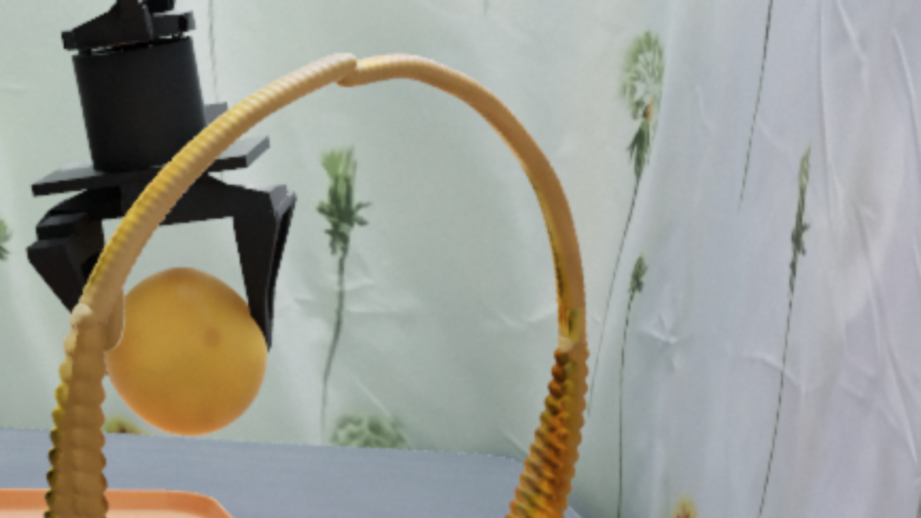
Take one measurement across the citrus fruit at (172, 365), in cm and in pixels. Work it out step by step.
True size ≈ 7.6 cm
Edge pixels: (129, 409), (241, 297)
Size in pixels = √((241 − 129)² + (409 − 297)²) = 158 px
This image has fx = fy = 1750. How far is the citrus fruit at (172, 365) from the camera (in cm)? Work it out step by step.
Distance from the camera = focal length × true size / size in pixels = 1750 × 7.6 / 158 = 84.2 cm
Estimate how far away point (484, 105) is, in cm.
62.2
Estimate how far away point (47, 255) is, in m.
0.818
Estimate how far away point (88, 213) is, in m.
0.858
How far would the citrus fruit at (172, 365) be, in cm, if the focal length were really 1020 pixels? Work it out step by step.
Distance from the camera = focal length × true size / size in pixels = 1020 × 7.6 / 158 = 49.1 cm
